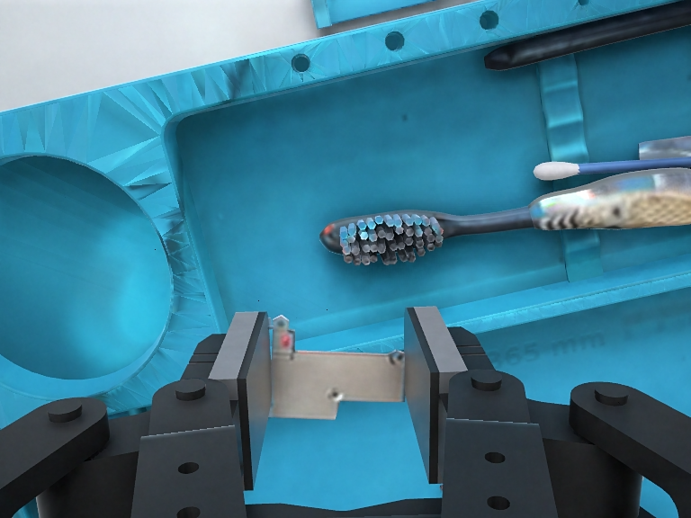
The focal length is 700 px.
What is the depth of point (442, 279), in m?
0.206
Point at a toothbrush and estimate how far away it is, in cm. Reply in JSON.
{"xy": [625, 197], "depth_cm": 18.8}
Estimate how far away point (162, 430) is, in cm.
10.2
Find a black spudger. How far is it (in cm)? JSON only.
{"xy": [534, 53], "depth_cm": 18.4}
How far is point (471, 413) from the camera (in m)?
0.105
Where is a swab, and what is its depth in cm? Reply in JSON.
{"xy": [546, 169], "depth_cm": 19.3}
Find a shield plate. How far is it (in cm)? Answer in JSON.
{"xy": [321, 396], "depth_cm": 16.1}
